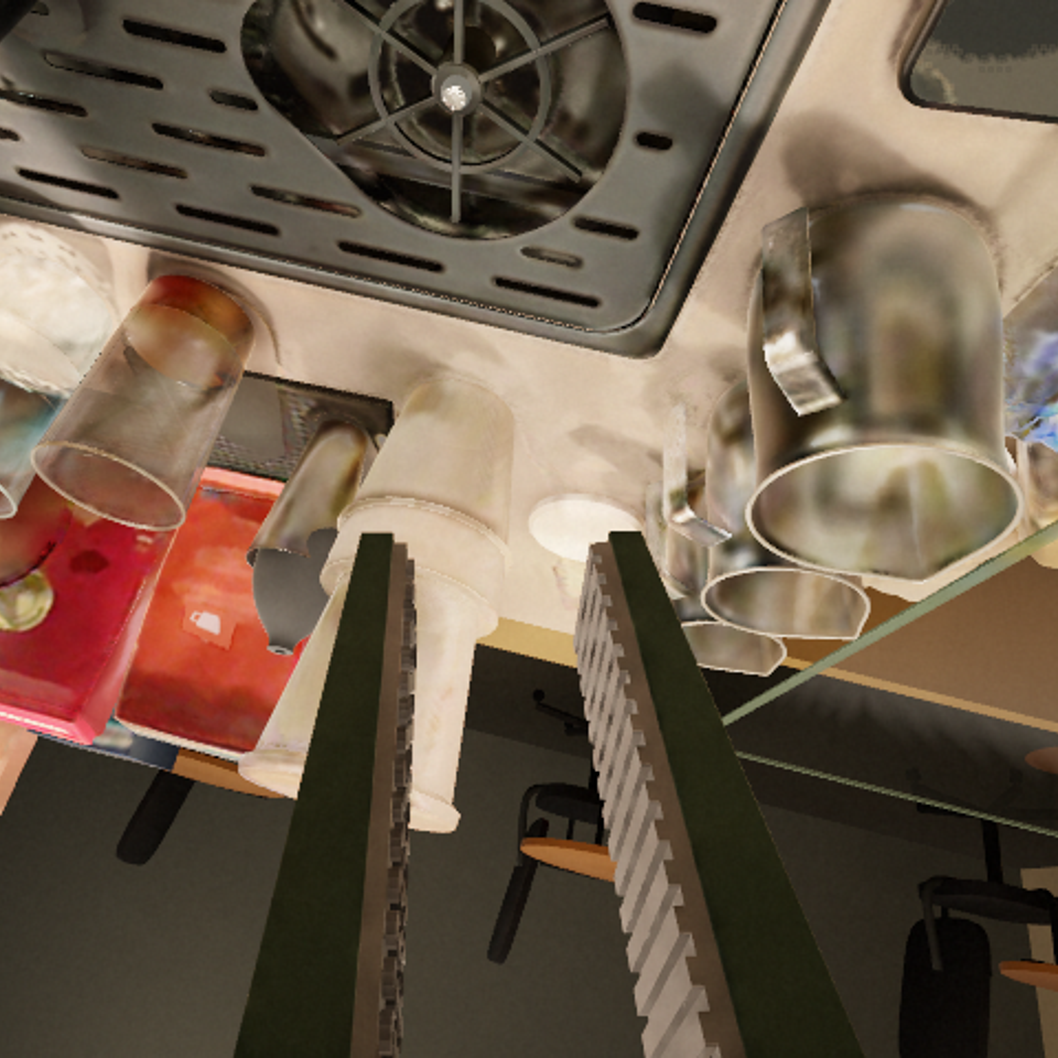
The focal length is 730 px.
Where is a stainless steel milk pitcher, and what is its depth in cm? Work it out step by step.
Position in the image: (898, 503)
Opposite edges: (884, 579), (888, 198)
Apparent span = sqrt((888 - 884)^2 + (579 - 198)^2) = 381 px
Physical span: about 12.2 cm
Depth = focal length * physical span / apparent span = 730 * 12.2 / 381 = 23.4 cm
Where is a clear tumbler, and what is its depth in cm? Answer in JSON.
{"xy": [27, 336], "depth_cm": 33.5}
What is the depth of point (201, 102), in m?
0.26
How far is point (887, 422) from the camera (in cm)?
19.7
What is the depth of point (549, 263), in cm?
29.0
